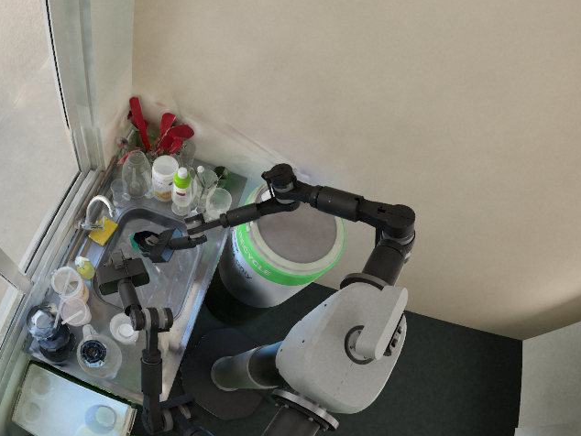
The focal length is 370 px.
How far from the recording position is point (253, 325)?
2.282m

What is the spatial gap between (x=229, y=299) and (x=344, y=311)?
3.555ft

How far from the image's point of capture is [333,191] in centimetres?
112.5

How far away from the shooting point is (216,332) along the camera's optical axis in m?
2.150

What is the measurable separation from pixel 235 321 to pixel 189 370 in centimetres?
40.1

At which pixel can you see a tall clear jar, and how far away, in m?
(136, 168), 1.280 m

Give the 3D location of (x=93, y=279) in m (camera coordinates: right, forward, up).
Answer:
(-0.717, 1.237, -0.241)

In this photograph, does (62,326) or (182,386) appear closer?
(62,326)

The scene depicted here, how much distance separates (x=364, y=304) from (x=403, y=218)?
0.996ft

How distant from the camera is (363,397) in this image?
755 millimetres

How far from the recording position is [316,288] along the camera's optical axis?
2.543 meters

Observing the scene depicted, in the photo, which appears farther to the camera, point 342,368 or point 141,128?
point 141,128

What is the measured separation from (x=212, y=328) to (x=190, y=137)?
124.6 centimetres

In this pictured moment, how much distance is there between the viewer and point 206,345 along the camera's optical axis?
2.095 metres

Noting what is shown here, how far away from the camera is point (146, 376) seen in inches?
34.62

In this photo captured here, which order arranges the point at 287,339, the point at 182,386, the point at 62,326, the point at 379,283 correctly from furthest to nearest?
the point at 182,386, the point at 62,326, the point at 287,339, the point at 379,283

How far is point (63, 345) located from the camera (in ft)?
3.430

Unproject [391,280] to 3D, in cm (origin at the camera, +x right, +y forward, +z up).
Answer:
(27.3, 97.7, -17.0)
